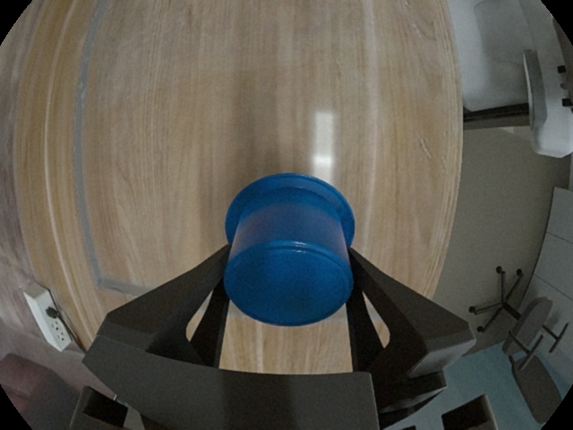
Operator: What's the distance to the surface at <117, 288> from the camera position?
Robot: 0.248 metres
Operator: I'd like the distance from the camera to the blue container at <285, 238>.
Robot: 0.085 metres
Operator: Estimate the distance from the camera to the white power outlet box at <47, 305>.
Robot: 0.249 metres
